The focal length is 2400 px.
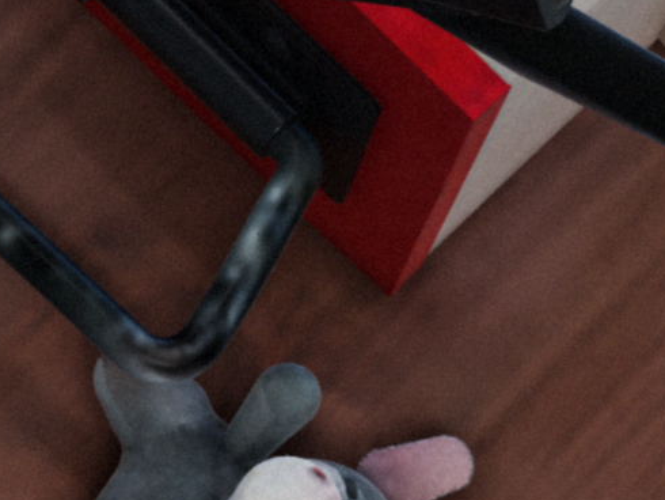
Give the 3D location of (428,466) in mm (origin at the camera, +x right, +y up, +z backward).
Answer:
(18, -40, -447)

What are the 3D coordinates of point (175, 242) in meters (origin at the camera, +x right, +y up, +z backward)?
(-0.031, 0.001, -0.467)

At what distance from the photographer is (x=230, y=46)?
430mm

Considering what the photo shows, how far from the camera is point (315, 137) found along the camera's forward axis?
43.7cm

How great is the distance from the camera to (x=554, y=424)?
466 millimetres

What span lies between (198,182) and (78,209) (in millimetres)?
25

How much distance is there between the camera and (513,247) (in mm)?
477

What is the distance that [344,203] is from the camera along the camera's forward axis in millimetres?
453

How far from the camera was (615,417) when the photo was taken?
1.535 ft

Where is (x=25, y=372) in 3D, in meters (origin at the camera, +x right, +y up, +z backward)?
(-0.058, -0.023, -0.454)

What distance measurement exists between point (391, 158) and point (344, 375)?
0.187ft

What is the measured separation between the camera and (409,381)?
1.524ft

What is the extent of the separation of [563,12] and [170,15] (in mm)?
289

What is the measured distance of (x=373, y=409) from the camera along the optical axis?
461 millimetres

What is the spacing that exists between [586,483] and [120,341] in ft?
0.342

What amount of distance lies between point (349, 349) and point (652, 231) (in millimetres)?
67

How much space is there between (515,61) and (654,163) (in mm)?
307

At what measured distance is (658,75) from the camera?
0.183 metres
